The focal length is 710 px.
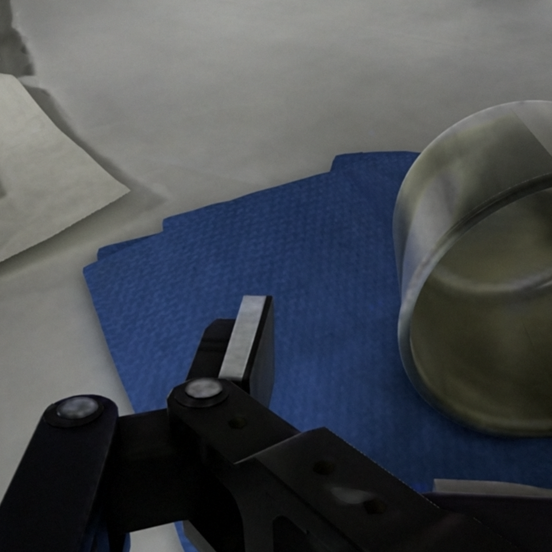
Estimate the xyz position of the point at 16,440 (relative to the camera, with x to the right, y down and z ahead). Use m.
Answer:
(-0.079, 0.050, 0.216)

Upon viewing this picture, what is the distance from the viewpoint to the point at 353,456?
8.9 centimetres

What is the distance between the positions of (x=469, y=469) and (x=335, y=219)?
113 mm

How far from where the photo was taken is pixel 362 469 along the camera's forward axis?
87mm

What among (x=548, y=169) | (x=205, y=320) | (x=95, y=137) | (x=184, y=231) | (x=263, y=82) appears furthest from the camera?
(x=263, y=82)

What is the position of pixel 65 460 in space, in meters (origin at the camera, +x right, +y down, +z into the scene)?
(-0.028, 0.025, 0.097)

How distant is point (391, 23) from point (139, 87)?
0.578 ft

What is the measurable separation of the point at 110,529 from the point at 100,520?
0.010 m

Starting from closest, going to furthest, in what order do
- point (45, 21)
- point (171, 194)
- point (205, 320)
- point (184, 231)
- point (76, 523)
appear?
1. point (76, 523)
2. point (205, 320)
3. point (184, 231)
4. point (171, 194)
5. point (45, 21)

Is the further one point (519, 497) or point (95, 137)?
point (95, 137)

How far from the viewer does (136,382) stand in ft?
0.732

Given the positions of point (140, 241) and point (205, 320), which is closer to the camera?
point (205, 320)

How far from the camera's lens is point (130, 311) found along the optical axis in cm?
24.7

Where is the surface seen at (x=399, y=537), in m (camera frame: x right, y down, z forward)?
(0.013, 0.028, 0.076)

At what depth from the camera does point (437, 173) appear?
0.632 feet

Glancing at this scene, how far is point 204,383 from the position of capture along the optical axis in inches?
4.43

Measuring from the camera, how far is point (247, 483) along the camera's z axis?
3.66 inches

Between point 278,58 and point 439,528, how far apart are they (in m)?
0.390

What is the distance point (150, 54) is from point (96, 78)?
43 mm

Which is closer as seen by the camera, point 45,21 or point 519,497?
point 519,497

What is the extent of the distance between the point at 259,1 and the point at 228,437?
1.520ft

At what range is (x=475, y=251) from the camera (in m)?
0.237

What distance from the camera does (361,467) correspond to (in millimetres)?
88
